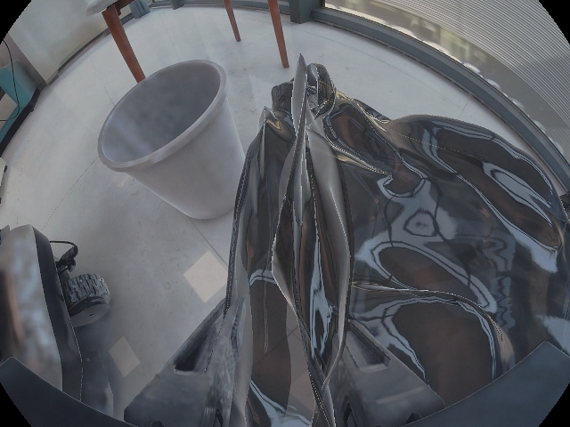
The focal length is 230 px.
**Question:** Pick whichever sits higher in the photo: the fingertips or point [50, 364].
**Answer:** the fingertips

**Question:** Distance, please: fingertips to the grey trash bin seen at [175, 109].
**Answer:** 44.7 cm

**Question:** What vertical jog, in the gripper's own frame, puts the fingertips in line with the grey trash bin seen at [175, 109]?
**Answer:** up: 20.5 cm

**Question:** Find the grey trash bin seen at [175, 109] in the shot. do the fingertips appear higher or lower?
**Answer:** lower

